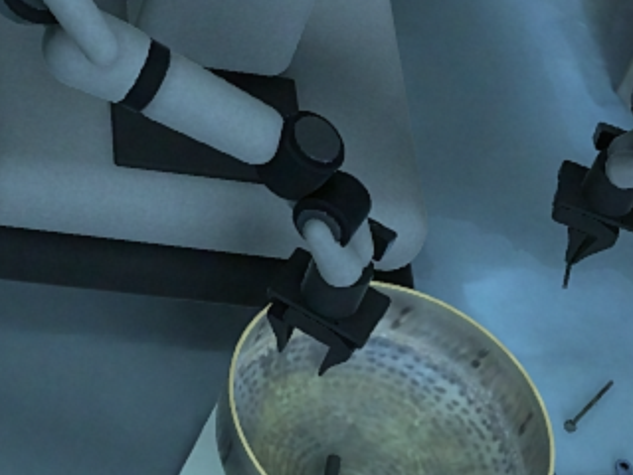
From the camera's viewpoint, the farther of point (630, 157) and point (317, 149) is point (630, 157).
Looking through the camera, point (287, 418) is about 250 cm away.
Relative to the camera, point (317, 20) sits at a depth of 264 cm.
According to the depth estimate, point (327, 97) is 256 cm from the camera.
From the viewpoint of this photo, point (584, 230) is 257 cm away.
